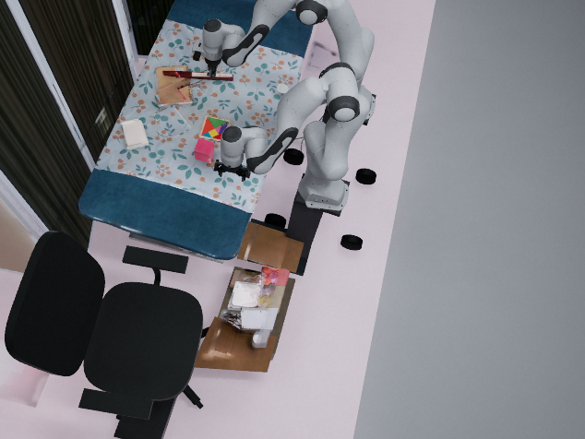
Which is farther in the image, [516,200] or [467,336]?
[516,200]

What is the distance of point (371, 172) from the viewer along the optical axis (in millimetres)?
3254

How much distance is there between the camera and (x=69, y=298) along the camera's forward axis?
2086 millimetres

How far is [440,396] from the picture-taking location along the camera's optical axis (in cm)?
290.4

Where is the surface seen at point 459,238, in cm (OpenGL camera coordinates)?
(97.0, -11.0, -327.3)

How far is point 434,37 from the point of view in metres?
3.864

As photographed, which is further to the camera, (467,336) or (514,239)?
(514,239)

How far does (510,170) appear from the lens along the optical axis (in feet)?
11.467

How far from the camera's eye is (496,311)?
3.118 metres

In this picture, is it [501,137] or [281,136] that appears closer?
[281,136]

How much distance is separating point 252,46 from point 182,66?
0.536m

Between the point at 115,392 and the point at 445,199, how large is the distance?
212.2cm

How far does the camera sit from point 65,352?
210.0 centimetres

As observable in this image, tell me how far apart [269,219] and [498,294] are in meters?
1.354

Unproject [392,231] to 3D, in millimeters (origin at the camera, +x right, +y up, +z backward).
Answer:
(579, -72, -3248)

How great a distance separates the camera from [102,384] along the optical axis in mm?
2313

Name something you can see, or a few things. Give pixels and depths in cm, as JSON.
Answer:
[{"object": "brown spiral notebook", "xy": [181, 91], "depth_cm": 261.7}, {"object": "white rectangular slab", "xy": [135, 129], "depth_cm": 250.7}, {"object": "pink cube", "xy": [200, 149], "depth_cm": 243.6}]

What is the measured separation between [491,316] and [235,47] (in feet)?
6.530
